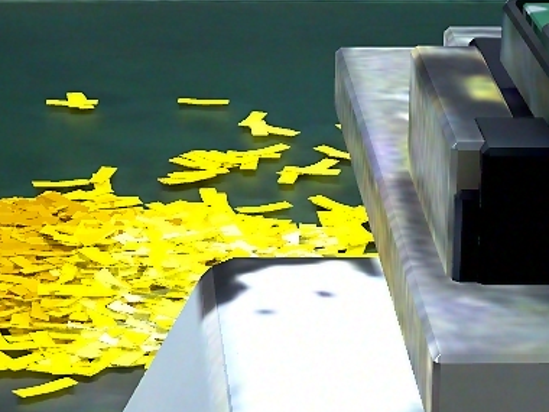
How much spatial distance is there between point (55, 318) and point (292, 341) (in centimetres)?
16.1

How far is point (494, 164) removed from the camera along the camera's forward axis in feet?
1.030

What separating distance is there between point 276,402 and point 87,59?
41.4cm

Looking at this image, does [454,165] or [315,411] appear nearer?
[454,165]

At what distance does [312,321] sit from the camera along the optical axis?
0.513 meters

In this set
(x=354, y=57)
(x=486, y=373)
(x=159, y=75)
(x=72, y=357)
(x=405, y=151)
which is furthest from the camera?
(x=159, y=75)

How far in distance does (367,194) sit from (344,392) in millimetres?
117

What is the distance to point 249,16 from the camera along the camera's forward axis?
0.934 metres

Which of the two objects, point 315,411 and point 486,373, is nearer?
point 486,373

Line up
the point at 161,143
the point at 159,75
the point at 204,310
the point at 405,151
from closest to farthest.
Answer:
1. the point at 405,151
2. the point at 204,310
3. the point at 161,143
4. the point at 159,75

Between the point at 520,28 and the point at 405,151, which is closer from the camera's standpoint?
the point at 520,28

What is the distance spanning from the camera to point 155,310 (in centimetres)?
65.4

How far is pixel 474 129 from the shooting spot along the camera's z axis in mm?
321

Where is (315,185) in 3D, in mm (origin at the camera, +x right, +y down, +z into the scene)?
(11, -5, 761)

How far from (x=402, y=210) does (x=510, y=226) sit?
0.095 feet

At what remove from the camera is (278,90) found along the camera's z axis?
2.788 ft

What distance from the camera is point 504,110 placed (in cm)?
32.9

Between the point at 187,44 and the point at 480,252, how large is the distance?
1.924ft

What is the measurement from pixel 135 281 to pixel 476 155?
1.159 feet

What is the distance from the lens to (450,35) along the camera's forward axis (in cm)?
41.3

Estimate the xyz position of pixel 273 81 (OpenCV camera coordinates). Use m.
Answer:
(0.000, -0.036, 0.859)

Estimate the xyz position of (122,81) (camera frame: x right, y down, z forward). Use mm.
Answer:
(-44, -36, 856)

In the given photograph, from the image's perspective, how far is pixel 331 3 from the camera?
3.125ft
